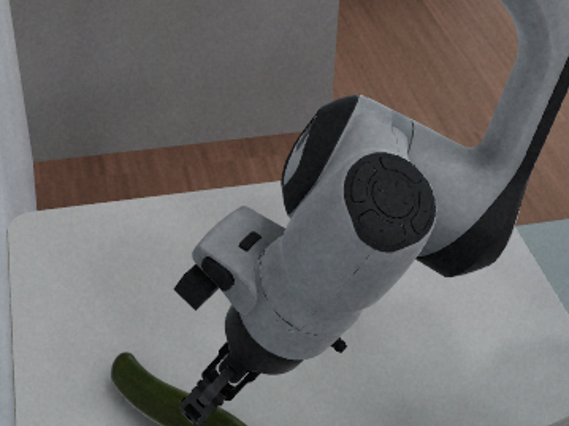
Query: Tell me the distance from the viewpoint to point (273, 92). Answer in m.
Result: The distance from the camera to point (273, 92) is 2.50 meters.
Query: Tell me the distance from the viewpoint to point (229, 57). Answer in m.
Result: The distance from the camera to point (229, 57) is 2.41 meters.
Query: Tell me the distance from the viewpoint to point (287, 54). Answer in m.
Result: The distance from the camera to point (287, 54) is 2.44 meters.
